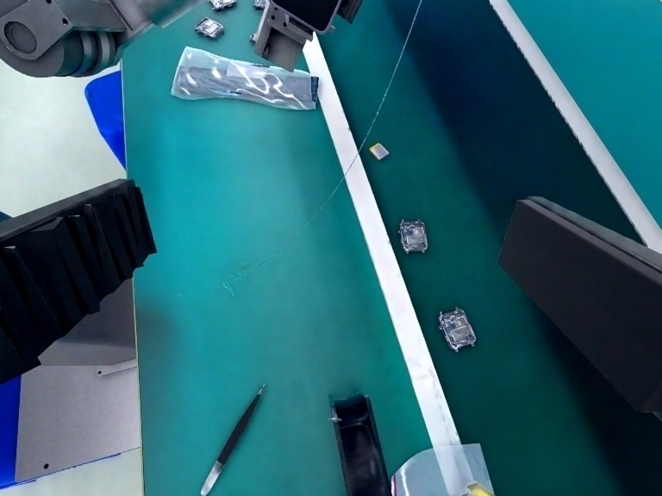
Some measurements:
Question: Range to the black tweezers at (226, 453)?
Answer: Around 39 centimetres.

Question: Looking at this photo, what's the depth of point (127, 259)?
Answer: About 8 centimetres from the camera.

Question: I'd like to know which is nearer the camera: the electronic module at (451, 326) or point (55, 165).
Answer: the electronic module at (451, 326)

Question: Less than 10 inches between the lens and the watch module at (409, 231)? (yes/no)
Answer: no

